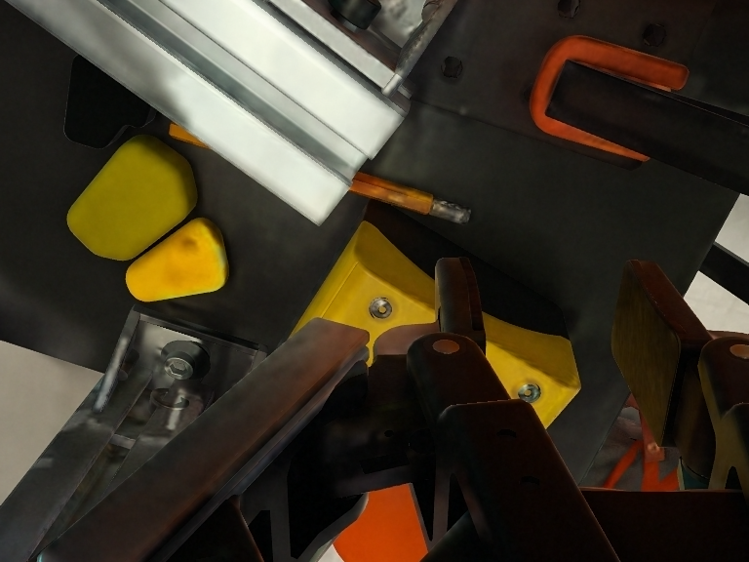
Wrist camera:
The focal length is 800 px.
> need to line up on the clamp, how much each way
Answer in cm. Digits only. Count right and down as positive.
[2.9, -3.5]
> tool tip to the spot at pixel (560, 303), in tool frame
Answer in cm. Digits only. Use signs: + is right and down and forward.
[2.5, 4.7, 9.2]
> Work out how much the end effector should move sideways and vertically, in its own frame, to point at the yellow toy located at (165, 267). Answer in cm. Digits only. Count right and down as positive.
[-11.0, 3.4]
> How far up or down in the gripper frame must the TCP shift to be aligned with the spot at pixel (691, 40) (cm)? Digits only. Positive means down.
-4.3
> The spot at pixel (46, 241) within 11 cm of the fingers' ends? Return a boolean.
False
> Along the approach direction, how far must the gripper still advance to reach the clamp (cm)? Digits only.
6.1
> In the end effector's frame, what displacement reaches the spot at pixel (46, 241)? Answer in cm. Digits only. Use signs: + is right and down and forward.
[-15.6, 3.0, 10.3]
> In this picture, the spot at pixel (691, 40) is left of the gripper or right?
right
